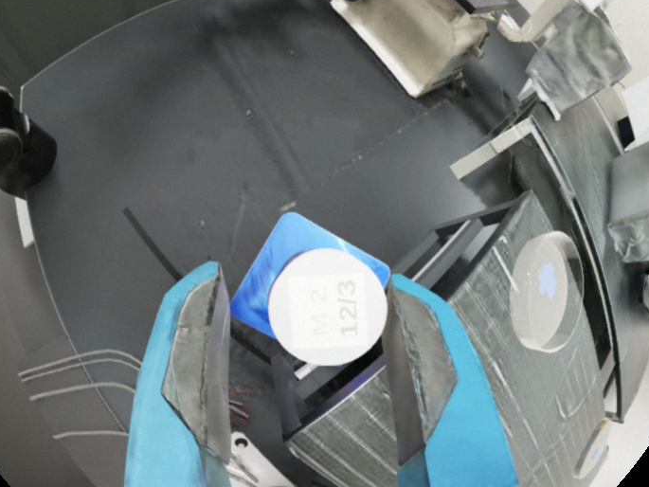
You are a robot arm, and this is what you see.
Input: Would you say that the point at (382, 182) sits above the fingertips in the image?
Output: yes
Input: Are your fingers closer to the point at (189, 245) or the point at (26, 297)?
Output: point at (189, 245)
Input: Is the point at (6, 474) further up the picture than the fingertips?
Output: no
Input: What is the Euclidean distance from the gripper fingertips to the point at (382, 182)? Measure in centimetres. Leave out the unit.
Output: 23.8
